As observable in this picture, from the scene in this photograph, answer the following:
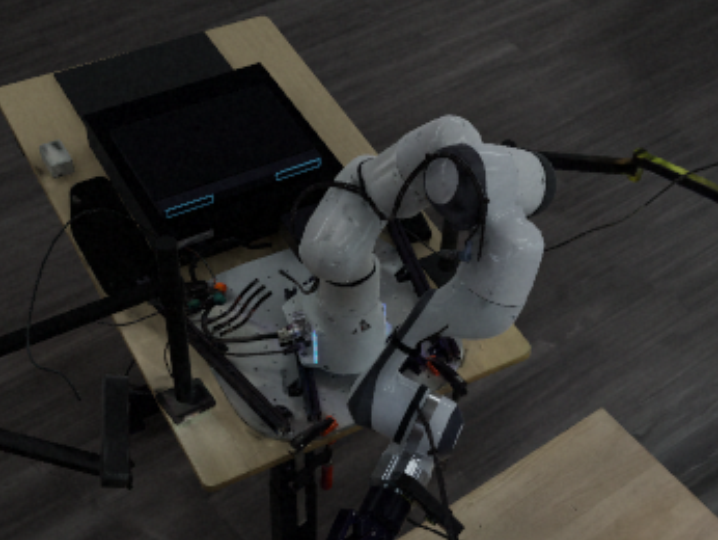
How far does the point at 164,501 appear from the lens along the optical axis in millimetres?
3079

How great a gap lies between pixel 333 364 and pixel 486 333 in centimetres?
51.2

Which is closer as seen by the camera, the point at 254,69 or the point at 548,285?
the point at 254,69

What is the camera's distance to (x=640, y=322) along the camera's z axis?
3.529 meters

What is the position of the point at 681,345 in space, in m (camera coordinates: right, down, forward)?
(0.936, 0.219, 3.474)

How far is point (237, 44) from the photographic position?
9.741ft

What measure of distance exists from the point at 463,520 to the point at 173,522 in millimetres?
1184

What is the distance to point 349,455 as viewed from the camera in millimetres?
3187

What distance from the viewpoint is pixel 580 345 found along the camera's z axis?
11.365 ft

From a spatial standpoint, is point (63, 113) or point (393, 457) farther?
point (63, 113)

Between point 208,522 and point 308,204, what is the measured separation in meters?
0.968

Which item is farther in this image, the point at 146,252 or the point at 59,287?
the point at 59,287

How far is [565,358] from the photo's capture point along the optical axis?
11.257 feet

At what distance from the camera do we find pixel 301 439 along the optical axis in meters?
2.125

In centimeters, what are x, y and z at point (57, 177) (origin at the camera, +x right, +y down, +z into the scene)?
(-64.1, -19.5, 262.1)

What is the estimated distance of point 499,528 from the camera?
2.058 metres

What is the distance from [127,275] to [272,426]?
474mm
